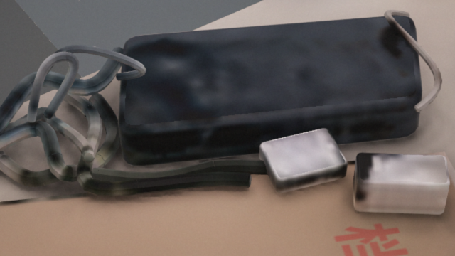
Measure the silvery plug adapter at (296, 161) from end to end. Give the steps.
True size: about 5.2 cm
Edge pixels: (266, 169), (341, 150)
Size in pixels = sqrt((341 - 266)^2 + (169 - 150)^2) = 77 px
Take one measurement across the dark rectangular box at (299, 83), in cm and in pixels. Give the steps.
True size: about 21.2 cm
Edge pixels: (119, 102), (420, 72)
Size in pixels = sqrt((420 - 119)^2 + (102 - 72)^2) = 302 px
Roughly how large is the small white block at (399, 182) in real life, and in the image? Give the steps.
True size: about 6.2 cm
Edge pixels: (352, 181), (449, 185)
Size in pixels = sqrt((449 - 352)^2 + (185 - 181)^2) = 97 px
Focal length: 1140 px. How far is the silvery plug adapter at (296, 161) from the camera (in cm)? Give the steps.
Depth = focal length * true size / size in pixels = 1140 * 5.2 / 77 = 77.0 cm
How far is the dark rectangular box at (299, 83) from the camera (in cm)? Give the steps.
Depth = focal length * true size / size in pixels = 1140 * 21.2 / 302 = 80.0 cm
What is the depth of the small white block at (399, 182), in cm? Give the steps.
Depth = focal length * true size / size in pixels = 1140 * 6.2 / 97 = 72.9 cm
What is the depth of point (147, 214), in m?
0.746
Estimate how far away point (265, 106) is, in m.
0.781
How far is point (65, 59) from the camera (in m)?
0.738
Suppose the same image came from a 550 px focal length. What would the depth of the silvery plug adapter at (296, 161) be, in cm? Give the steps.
Depth = focal length * true size / size in pixels = 550 * 5.2 / 77 = 37.1 cm
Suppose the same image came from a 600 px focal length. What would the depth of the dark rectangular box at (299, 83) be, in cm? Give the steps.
Depth = focal length * true size / size in pixels = 600 * 21.2 / 302 = 42.1 cm
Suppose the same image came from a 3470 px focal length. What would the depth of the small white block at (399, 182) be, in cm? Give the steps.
Depth = focal length * true size / size in pixels = 3470 * 6.2 / 97 = 221.8 cm
